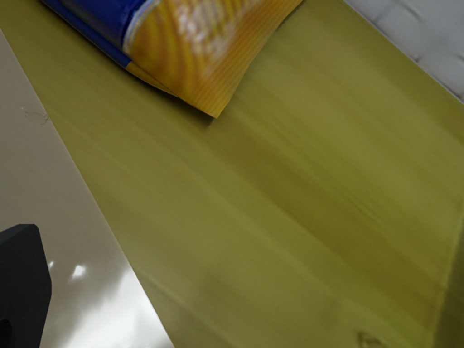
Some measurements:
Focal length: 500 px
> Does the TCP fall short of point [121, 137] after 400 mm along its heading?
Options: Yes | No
No
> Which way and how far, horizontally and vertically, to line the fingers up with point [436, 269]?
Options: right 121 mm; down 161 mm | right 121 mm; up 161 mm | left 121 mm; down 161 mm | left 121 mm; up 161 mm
right 121 mm; down 161 mm
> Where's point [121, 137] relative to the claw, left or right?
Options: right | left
left
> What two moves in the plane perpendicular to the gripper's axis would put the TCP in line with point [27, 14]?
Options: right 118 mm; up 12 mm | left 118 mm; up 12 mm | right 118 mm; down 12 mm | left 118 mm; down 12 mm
left 118 mm; down 12 mm
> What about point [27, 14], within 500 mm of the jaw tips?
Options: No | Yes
Yes
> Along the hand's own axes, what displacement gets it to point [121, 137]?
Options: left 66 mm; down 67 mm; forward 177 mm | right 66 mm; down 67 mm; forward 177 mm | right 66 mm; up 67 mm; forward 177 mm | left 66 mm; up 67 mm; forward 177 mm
left 66 mm; down 67 mm; forward 177 mm
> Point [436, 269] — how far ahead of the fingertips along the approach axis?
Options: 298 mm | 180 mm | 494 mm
180 mm
